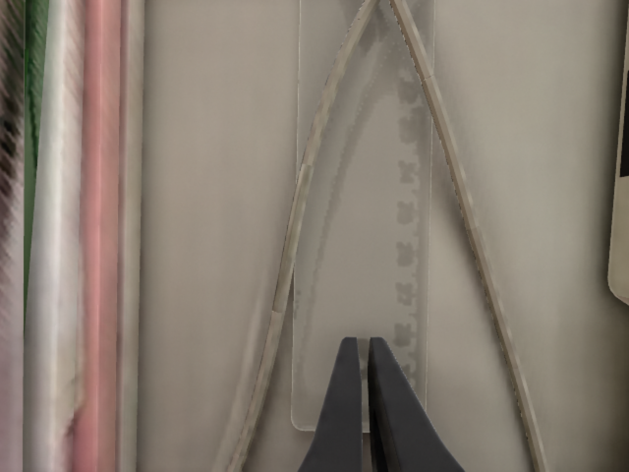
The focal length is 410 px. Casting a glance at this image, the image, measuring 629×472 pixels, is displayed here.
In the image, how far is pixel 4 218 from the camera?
0.241ft

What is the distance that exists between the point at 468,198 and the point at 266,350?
61 mm

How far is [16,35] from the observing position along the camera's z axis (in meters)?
0.076

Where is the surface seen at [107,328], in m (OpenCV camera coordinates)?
(-0.046, 0.021, 0.094)

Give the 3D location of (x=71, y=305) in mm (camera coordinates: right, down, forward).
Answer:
(-51, 14, 89)

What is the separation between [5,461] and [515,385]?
4.21 inches

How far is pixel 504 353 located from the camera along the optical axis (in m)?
0.101

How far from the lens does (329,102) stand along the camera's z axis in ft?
0.322

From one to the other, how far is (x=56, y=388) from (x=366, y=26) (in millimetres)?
104

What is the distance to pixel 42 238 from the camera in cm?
8.4

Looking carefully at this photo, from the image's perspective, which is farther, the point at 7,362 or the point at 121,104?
the point at 121,104

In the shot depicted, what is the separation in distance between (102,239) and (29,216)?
14mm

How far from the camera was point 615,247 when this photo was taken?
9.4cm

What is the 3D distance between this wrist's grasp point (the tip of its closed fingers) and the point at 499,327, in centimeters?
3.5

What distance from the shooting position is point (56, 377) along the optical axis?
85 millimetres

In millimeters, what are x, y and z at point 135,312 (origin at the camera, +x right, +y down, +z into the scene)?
(-44, 19, 104)

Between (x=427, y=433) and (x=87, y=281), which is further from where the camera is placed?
(x=87, y=281)

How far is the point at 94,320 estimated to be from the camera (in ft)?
0.298

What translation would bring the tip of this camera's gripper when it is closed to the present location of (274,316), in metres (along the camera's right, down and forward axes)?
(-0.021, -0.009, 0.001)

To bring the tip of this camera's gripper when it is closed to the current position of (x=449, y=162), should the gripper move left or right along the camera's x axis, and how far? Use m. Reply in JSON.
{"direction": "right", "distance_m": 0.021}

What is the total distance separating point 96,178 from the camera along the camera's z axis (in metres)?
0.091

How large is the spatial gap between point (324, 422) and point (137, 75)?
0.296ft

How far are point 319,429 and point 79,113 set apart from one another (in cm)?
7.9
